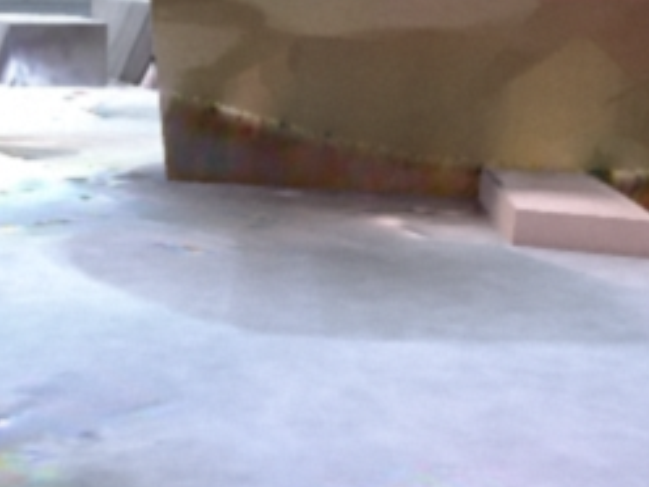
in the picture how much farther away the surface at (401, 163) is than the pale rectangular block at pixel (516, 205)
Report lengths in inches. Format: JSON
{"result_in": 6.8}
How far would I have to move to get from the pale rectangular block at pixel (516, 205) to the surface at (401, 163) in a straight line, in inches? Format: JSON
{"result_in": 7.7}
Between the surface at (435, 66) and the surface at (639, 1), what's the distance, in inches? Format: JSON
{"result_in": 7.2}
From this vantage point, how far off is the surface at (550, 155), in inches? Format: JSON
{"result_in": 38.9}
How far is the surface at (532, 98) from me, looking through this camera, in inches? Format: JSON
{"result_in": 38.3}
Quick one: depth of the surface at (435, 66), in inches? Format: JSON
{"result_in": 38.3}
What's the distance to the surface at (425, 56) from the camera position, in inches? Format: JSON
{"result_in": 38.2}
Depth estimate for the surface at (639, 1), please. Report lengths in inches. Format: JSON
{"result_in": 37.0}
